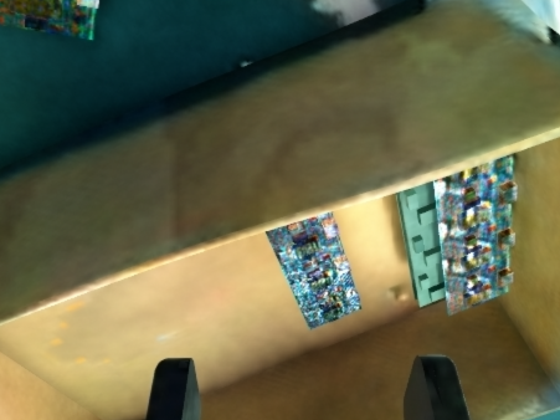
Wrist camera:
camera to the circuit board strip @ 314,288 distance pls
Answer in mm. 275 mm
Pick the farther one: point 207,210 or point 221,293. Point 221,293
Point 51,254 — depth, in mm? 151 mm
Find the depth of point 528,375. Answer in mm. 278 mm
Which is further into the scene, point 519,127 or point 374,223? Point 374,223
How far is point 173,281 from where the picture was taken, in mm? 250 mm
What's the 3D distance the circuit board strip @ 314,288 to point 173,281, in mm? 71 mm
